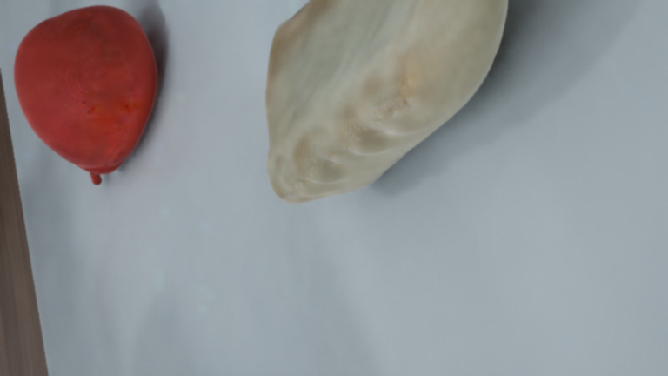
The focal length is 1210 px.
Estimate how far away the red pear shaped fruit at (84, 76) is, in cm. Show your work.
Real span ≈ 7.7 cm
Opposite edges: (34, 26), (142, 133)
Apparent span = √((142 - 34)² + (133 - 26)²) = 152 px
Depth = focal length · real span / apparent span = 1210 · 7.7 / 152 = 61.3 cm
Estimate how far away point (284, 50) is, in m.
0.390
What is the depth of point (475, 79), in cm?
32.2
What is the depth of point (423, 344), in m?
0.375
